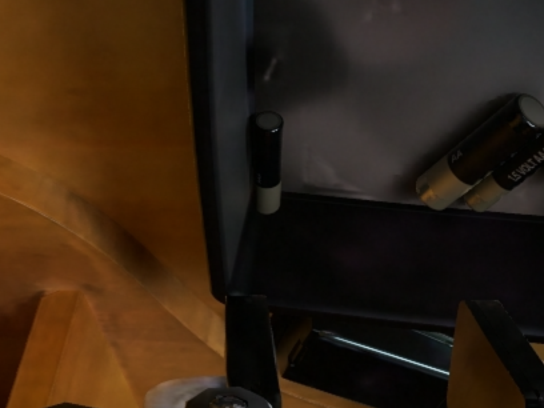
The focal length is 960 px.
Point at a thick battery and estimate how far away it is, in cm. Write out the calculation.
Location: (467, 164)
Endpoints: (421, 201), (542, 104)
Size in pixels = √((542 - 421)² + (201 - 104)²) = 155 px
Actual size ≈ 5.0 cm
Distance = focal length · actual size / size in pixels = 960 · 5.0 / 155 = 31.0 cm
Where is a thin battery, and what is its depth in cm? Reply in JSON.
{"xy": [263, 156], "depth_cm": 32.5}
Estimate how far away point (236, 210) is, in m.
0.325
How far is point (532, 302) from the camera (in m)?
0.328
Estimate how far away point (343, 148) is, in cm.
33.0
